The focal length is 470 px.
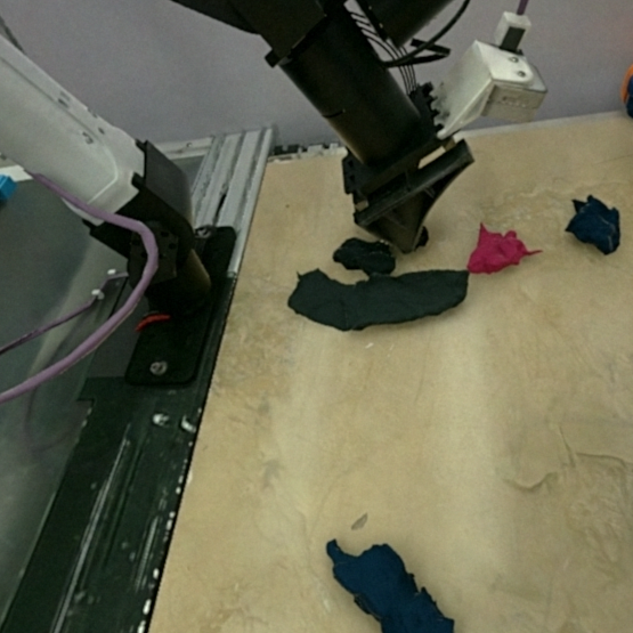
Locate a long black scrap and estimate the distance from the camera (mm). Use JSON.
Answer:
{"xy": [333, 311], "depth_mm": 442}

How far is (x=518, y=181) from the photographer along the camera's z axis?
494 mm

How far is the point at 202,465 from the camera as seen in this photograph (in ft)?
1.246

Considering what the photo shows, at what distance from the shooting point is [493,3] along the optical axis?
0.509 meters

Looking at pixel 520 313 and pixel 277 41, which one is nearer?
pixel 277 41

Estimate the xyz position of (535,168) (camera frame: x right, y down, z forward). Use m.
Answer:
(0.231, -0.156, 0.501)

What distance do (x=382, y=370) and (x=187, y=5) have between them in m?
0.285

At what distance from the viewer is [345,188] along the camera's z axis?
0.398 metres

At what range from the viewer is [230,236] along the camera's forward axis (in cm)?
52.3

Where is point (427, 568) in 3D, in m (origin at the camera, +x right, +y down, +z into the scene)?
(0.071, 0.162, 0.304)

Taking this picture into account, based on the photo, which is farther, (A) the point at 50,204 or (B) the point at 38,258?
(A) the point at 50,204

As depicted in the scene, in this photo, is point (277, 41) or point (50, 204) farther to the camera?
point (50, 204)

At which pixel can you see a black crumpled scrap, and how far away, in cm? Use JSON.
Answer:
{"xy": [366, 254], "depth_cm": 45.4}

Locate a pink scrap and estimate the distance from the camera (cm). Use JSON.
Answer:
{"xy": [498, 249], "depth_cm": 42.8}

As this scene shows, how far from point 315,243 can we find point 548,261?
0.225 m

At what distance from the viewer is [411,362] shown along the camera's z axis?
15.56 inches

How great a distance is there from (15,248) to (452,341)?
0.556 metres

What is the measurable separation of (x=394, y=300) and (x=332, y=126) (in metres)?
0.153

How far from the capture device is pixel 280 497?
35.1 centimetres

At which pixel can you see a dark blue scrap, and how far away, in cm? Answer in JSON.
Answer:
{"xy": [380, 568], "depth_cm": 28.9}

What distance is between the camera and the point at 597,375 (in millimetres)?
355
